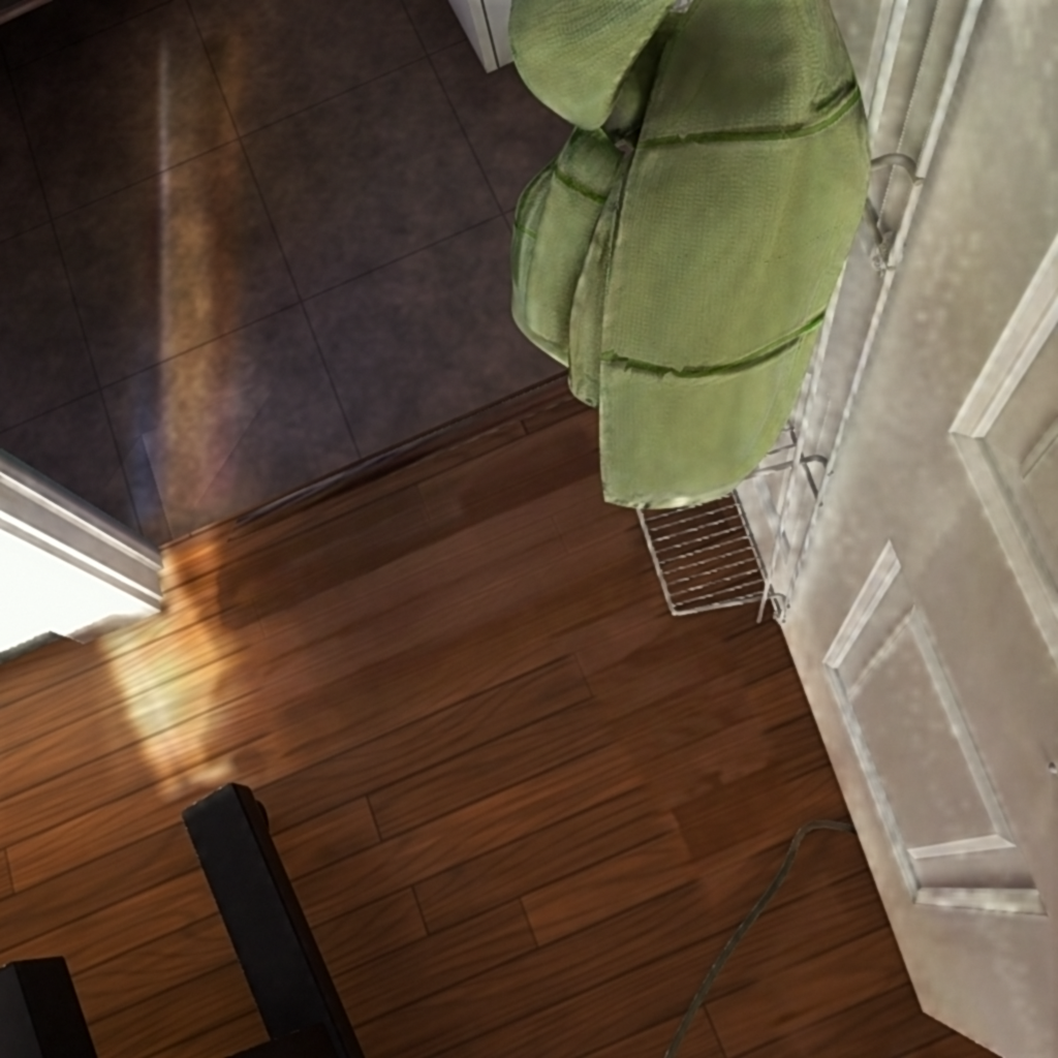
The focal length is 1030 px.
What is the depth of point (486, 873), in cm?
115.8
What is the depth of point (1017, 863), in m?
0.61
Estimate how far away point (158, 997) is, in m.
1.17
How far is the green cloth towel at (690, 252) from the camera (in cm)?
41.4
